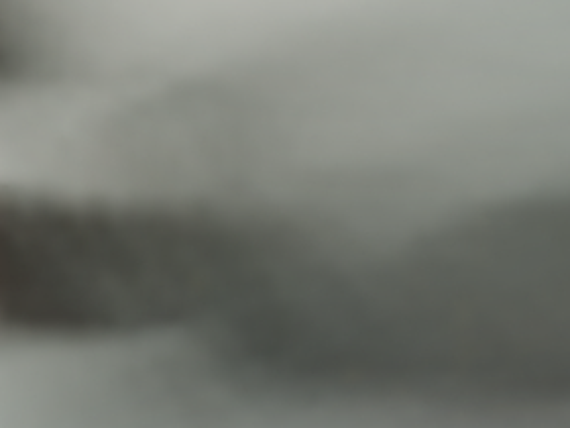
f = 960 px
How much is the distance from the spot at (550,119) to the spot at (406,376)? I need it in mm.
Answer:
61
If you stretched a string from the spot at (115,223) straight to the spot at (334,198), how long would it be? I need it in mm.
Answer:
50
Let me know the depth of the spot at (115,223). I need it in mm.
Answer:
213
what depth is the spot at (550,119) at
I need it in mm.
Answer:
196
Give the depth of the spot at (528,127) relative to the camera. I need it in mm.
Answer:
197
I'd like the distance from the camera to the spot at (406,376). I need it in mm.
Answer:
206
i need the depth for the spot at (45,115)
I need it in mm.
Answer:
213
i need the depth for the spot at (334,198)
I need it in mm.
Answer:
205
